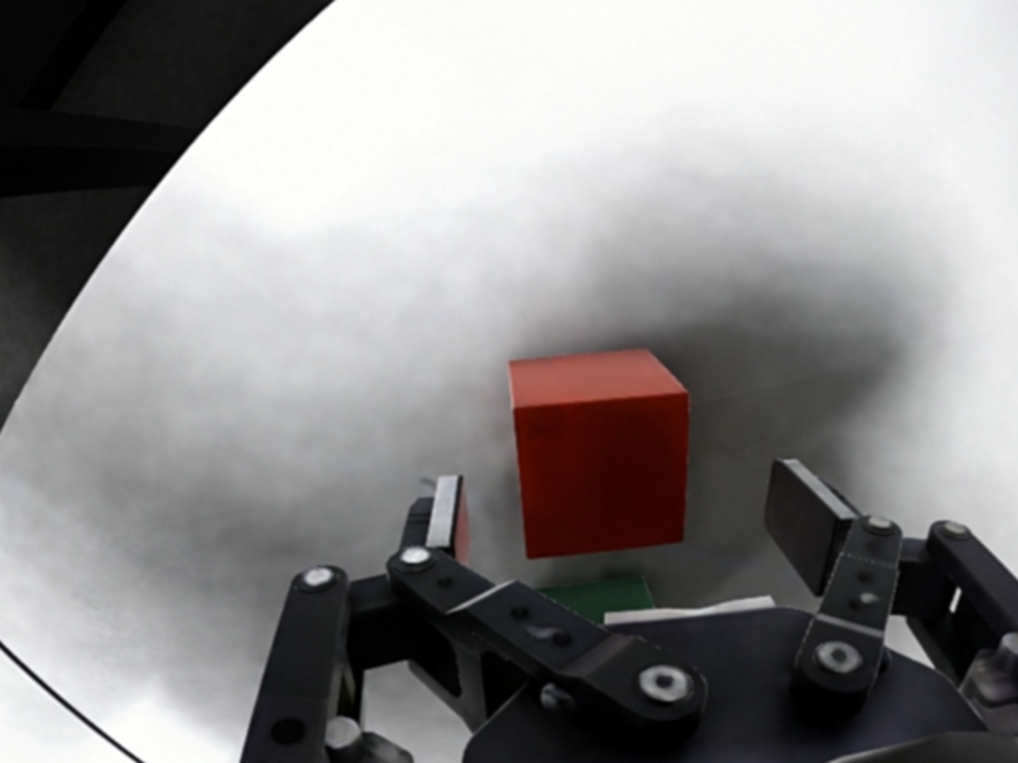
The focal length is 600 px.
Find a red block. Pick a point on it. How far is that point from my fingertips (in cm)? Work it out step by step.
Where the fingertips would meet: pixel (615, 480), depth: about 17.0 cm
Red block: pixel (599, 451), depth: about 16.6 cm
Forward = object depth - fingertip depth = 16.6 - 17.0 = -0.4 cm
Right of the fingertips: about -0.6 cm
Down from the fingertips: about -0.9 cm
Straight-line distance = sqrt(forward^2 + right^2 + down^2) = sqrt((-0.4)^2 + (-0.6)^2 + (-0.9)^2) = 1.2 cm
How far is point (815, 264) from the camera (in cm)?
19.2
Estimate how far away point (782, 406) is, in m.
0.213
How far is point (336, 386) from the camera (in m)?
0.209
